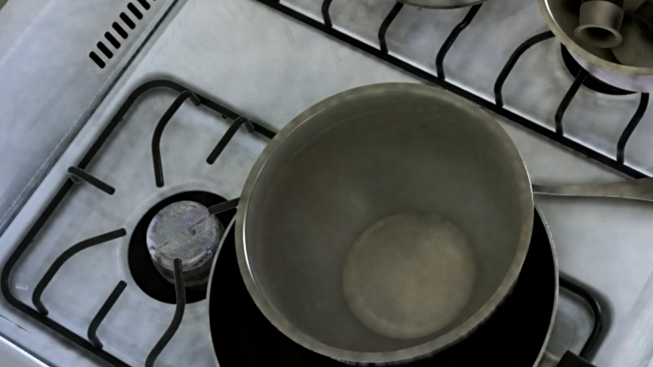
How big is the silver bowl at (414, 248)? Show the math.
Physical span ≈ 21.5 cm
Opposite edges: (332, 357), (437, 87)
Span in pixels = √((437 − 332)² + (357 − 87)²) = 290 px
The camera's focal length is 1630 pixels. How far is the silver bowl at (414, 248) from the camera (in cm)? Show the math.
Depth = focal length × physical span ÷ span in pixels = 1630 × 21.5 ÷ 290 = 120.8 cm
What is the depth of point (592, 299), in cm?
126.4
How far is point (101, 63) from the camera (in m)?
1.39
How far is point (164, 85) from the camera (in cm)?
141.0
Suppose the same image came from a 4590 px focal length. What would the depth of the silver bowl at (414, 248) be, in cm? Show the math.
Depth = focal length × physical span ÷ span in pixels = 4590 × 21.5 ÷ 290 = 340.3 cm
